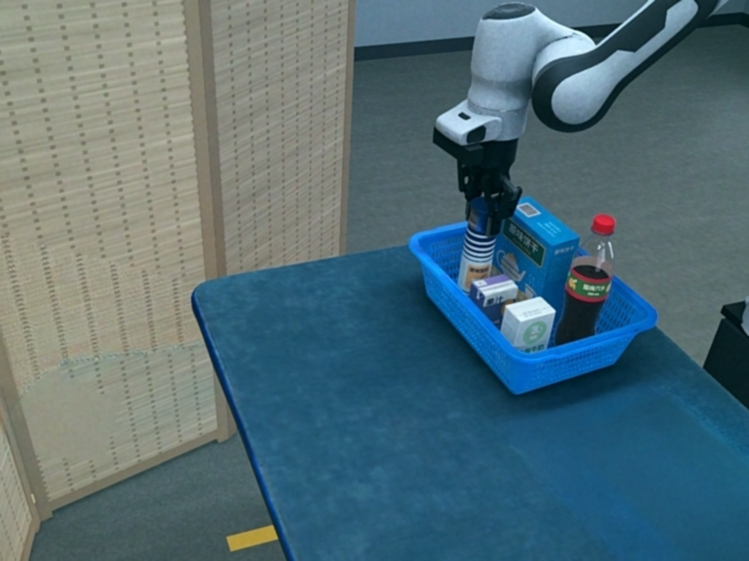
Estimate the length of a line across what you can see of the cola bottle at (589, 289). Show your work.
Physical size ≈ 6.4 cm
Endpoints: (565, 284), (608, 294)
Size in pixels = √((608 − 565)² + (294 − 284)²) = 44 px
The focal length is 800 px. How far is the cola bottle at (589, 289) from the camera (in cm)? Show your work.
Distance from the camera = focal length × physical size ÷ size in pixels = 800 × 6.4 ÷ 44 = 116.4 cm
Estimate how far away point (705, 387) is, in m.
1.229
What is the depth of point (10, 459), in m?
1.721
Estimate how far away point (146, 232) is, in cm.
168.3
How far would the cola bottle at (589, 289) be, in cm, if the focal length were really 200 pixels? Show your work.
Distance from the camera = focal length × physical size ÷ size in pixels = 200 × 6.4 ÷ 44 = 29.1 cm
